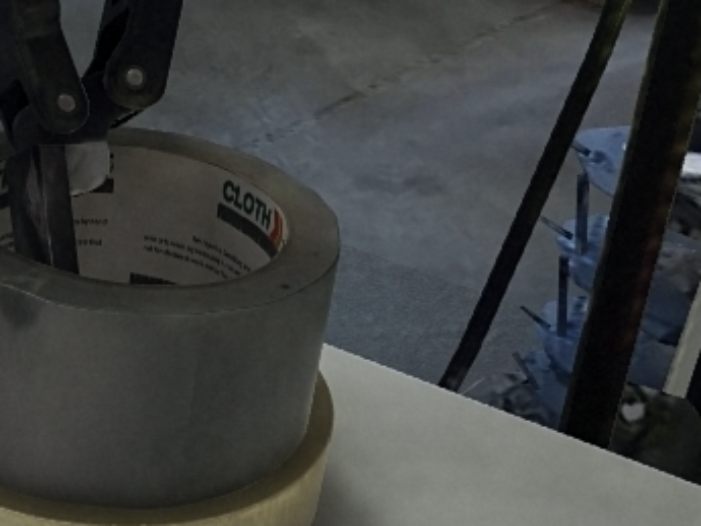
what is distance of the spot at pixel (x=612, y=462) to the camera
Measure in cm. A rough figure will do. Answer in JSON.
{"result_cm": 41}
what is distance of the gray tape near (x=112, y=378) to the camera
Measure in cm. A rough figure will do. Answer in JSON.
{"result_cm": 29}
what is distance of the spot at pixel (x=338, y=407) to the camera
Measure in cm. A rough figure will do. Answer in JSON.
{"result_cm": 41}
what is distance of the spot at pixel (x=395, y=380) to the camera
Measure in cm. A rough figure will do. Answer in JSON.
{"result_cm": 42}
